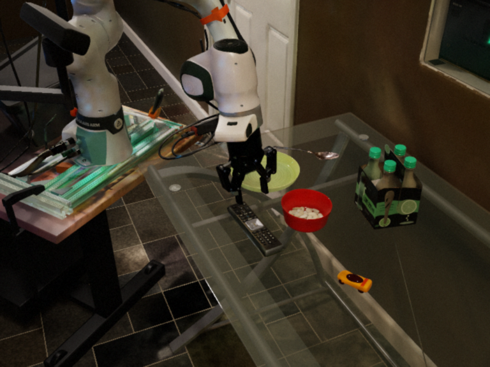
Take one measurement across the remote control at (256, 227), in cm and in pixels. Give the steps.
Actual span ~ 4.7 cm
Edge pixels: (246, 236), (263, 223)
Span in pixels = sqrt((263 - 246)**2 + (236 - 223)**2) = 21 px
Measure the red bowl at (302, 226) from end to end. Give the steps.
Actual span ~ 11.7 cm
Edge pixels: (282, 210), (331, 210)
Span in pixels = 331 - 282 = 49 px
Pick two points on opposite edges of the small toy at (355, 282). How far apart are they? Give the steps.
Actual span ~ 7.0 cm
Edge pixels: (337, 275), (370, 288)
Span in pixels = sqrt((370 - 337)**2 + (288 - 275)**2) = 35 px
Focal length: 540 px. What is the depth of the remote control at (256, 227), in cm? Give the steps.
Distance = focal length * actual span / span in pixels = 540 * 4.7 / 21 = 120.9 cm
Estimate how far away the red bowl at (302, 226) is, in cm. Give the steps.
Distance = focal length * actual span / span in pixels = 540 * 11.7 / 49 = 128.9 cm
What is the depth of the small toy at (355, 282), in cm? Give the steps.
Distance = focal length * actual span / span in pixels = 540 * 7.0 / 35 = 108.0 cm
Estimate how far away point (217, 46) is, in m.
1.055
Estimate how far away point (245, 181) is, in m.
1.428
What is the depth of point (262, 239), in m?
1.199
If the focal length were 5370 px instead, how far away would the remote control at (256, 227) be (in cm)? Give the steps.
Distance = focal length * actual span / span in pixels = 5370 * 4.7 / 21 = 1201.9 cm
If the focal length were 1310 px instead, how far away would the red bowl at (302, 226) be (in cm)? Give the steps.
Distance = focal length * actual span / span in pixels = 1310 * 11.7 / 49 = 312.8 cm
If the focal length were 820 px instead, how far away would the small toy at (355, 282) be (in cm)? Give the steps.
Distance = focal length * actual span / span in pixels = 820 * 7.0 / 35 = 164.0 cm
